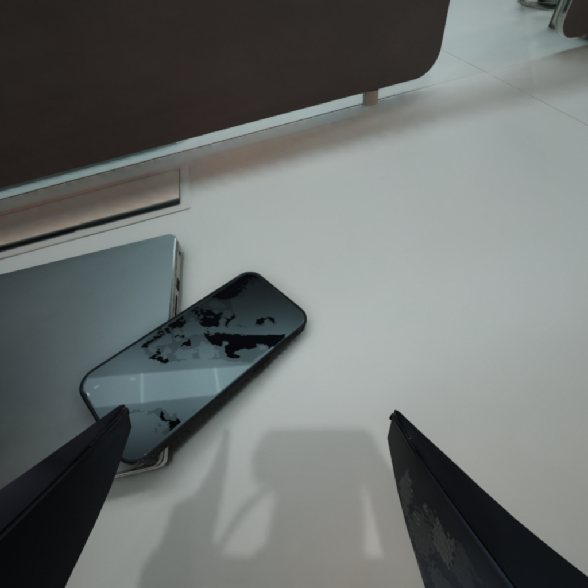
- ok so the hatch cover at pixel <103, 198> and the spot at <374, 375>, which one is further away from the camera in this shot
Answer in a sentence.
- Seen from the camera, of the hatch cover at pixel <103, 198> and the spot at <374, 375> the further one is the hatch cover at pixel <103, 198>.
- ok so the spot at <386, 82> and the black phone at pixel <175, 355>, which one is further away from the camera in this shot
Answer in a sentence.
- Seen from the camera, of the spot at <386, 82> and the black phone at pixel <175, 355> the further one is the spot at <386, 82>.
- ok so the spot at <147, 193> and the spot at <132, 522>, which one is further away from the camera in this shot
Answer in a sentence.
- Seen from the camera, of the spot at <147, 193> and the spot at <132, 522> the further one is the spot at <147, 193>.
- ok so the spot at <95, 424> and the spot at <322, 320>, which one is further away from the camera in this shot
Answer in a sentence.
- Seen from the camera, of the spot at <95, 424> and the spot at <322, 320> the further one is the spot at <322, 320>.
- How far away does the spot at <58, 359> sit from the point where this was shot? Answer in a sentence.
- The spot at <58, 359> is at a depth of 10.1 inches.
- need distance the black phone at pixel <175, 355> to the spot at <147, 193>
Answer in a sentence.
- The estimated distance from the spot at <147, 193> to the black phone at pixel <175, 355> is 11.5 inches.
- Give an estimate of the distance between the spot at <374, 375> and the hatch cover at pixel <103, 198>. Answer in a sentence.
- The segment joining the spot at <374, 375> and the hatch cover at pixel <103, 198> has a length of 17.1 inches.
